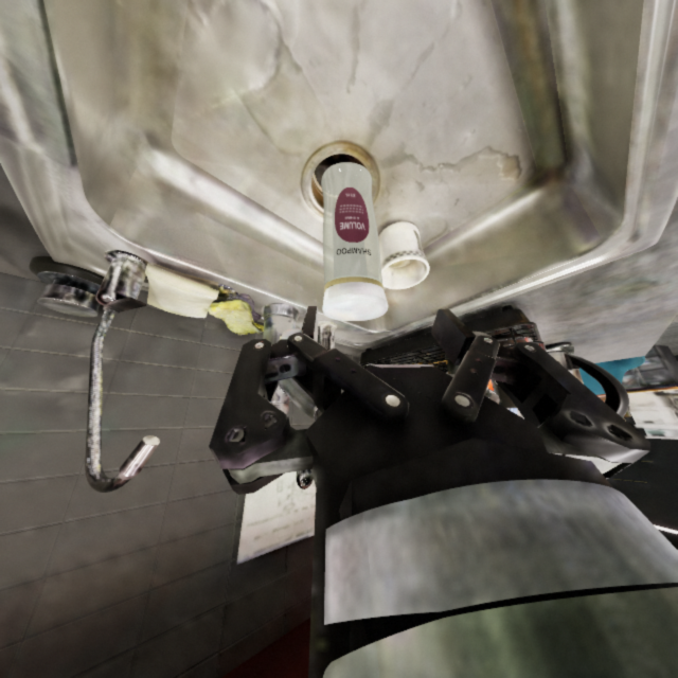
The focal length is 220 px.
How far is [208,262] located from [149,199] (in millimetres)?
91

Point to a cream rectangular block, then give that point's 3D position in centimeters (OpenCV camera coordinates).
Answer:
(165,290), at (-21.8, -6.1, 27.4)

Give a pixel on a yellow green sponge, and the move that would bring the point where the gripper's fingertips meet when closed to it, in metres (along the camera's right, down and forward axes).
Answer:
(242,304), offset (-0.175, -0.030, 0.164)

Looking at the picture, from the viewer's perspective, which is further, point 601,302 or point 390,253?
point 601,302

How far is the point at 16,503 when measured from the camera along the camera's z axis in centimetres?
23.7

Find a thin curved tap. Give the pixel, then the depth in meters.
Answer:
(100,479), 0.154 meters

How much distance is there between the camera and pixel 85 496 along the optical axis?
0.27 m

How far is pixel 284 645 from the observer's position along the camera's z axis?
1.103ft

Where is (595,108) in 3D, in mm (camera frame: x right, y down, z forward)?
(230, -207, 195)

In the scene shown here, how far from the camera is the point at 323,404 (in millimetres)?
104

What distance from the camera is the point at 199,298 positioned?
287 millimetres

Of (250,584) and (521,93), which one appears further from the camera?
(250,584)

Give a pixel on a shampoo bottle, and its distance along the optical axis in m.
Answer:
[350,204], 0.255 m

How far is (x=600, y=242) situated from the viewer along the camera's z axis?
0.867 ft

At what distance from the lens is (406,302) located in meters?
0.48

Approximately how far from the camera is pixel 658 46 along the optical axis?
122 millimetres

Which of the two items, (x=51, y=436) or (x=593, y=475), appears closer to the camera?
(x=593, y=475)

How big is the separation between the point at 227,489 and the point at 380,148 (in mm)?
555

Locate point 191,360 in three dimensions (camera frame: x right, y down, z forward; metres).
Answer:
(-0.260, 0.038, 0.383)

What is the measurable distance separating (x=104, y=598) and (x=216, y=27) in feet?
1.96

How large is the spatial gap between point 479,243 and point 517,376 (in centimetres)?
36.4
